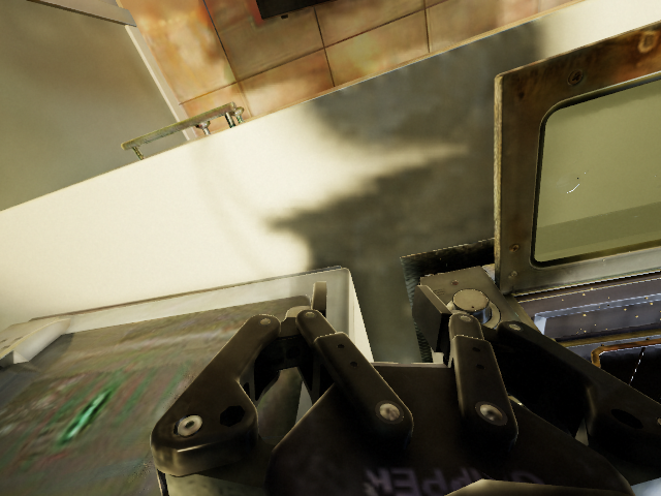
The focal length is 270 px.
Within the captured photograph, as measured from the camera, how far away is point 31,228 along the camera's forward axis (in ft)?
1.095

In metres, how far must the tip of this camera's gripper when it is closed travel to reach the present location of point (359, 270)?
0.175

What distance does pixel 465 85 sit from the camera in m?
0.231

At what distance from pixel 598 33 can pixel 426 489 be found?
328 millimetres

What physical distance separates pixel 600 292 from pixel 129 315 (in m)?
0.525

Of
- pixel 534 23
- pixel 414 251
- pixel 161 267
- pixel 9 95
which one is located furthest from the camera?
pixel 9 95

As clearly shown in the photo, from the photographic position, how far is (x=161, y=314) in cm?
32.3

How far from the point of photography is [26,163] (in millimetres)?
564

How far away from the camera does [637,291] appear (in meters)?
0.250

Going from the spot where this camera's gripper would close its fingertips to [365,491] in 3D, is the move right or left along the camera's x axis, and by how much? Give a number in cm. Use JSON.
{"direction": "left", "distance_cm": 1.7}

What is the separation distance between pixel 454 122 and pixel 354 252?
17.0cm

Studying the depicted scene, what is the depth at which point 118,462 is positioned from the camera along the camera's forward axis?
0.588 feet

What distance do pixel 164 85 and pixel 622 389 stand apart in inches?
54.37

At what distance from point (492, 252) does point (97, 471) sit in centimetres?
40.2

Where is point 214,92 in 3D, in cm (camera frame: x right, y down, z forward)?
(-46.4, -62.1, 106.2)

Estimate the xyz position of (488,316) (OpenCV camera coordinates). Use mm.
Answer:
(137, 60, 230)

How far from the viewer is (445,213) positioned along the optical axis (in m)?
0.295

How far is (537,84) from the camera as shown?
173mm

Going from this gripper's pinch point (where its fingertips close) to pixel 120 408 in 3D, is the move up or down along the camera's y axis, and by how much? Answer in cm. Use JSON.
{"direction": "down", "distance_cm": 10.0}

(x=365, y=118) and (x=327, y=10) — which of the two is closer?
(x=365, y=118)

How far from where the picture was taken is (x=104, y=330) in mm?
326

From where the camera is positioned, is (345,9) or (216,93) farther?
(216,93)

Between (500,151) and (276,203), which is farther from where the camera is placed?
(276,203)

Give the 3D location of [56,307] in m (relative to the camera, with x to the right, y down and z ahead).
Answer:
(-0.422, 0.091, 0.409)

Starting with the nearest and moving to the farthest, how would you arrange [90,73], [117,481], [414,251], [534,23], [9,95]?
[117,481] < [534,23] < [414,251] < [9,95] < [90,73]

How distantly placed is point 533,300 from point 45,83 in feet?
3.471

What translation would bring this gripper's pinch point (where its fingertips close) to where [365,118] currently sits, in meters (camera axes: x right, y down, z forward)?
(0.009, -0.151, 0.081)
